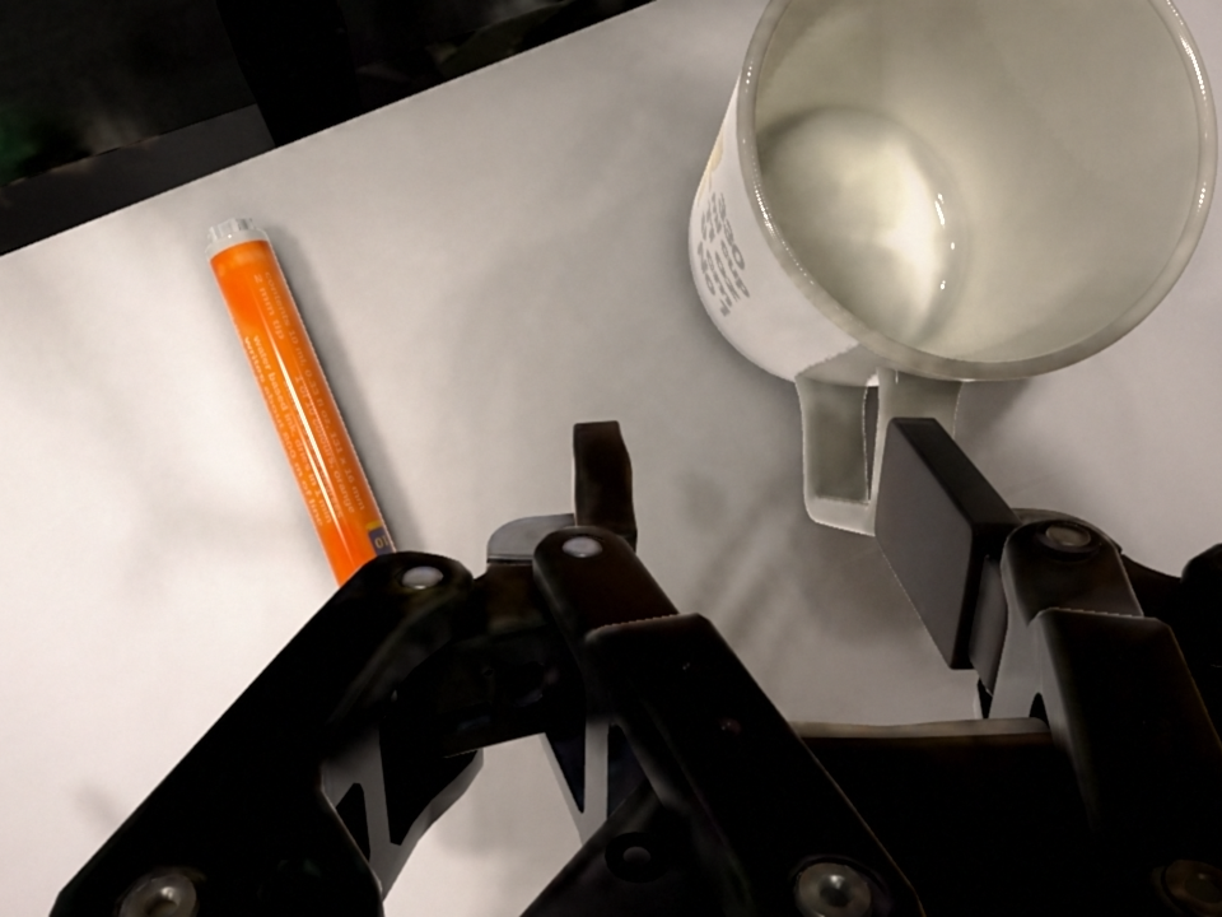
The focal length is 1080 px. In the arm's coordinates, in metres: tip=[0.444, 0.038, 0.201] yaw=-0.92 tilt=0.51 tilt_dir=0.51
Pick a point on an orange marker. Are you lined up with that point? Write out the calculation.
Orange marker: at (348, 521)
Going straight down, the gripper lands at: (633, 494)
Gap right in the image ~ -0.073 m
Gap up in the image ~ -0.007 m
Image right, in the arm's axes = (cos(yaw), sin(yaw)) = (cos(-0.92), sin(-0.92)) = (0.606, -0.796)
Image up, in the arm's axes = (-sin(yaw), cos(yaw)) = (0.796, 0.606)
Move = gap right * image right + gap up * image up = -0.073 * (0.606, -0.796) + (-0.007) * (0.796, 0.606) = (-0.050, 0.054) m
New position = tip + move = (0.444, 0.038) + (-0.050, 0.054) = (0.394, 0.092) m
Length of the move = sqrt((-0.050)**2 + 0.054**2) = 0.074 m
Lined up (within 0.02 m)? 0.074 >= 0.02, so no
